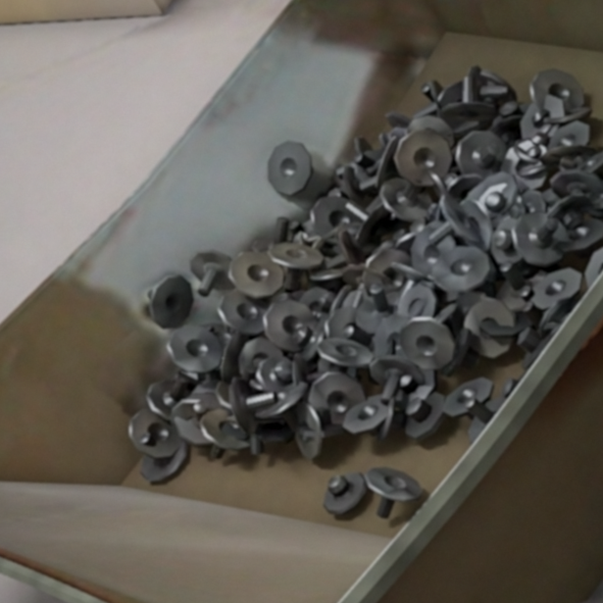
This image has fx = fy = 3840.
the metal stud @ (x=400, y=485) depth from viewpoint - 56 cm
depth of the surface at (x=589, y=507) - 52 cm
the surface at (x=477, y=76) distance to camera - 61 cm
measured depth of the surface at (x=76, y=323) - 61 cm
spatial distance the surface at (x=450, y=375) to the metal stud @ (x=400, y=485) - 2 cm
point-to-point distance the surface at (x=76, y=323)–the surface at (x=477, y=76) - 7 cm
